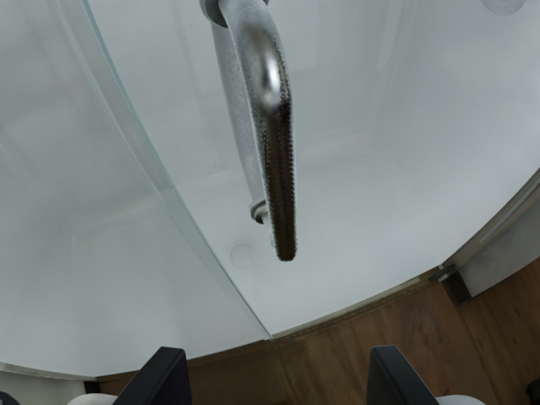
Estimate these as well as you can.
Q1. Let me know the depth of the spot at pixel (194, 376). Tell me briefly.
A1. It's about 1043 mm away.

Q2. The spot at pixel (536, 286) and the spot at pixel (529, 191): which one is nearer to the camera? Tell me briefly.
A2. The spot at pixel (529, 191) is closer to the camera.

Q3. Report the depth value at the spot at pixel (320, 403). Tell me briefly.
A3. Estimated at 966 mm.

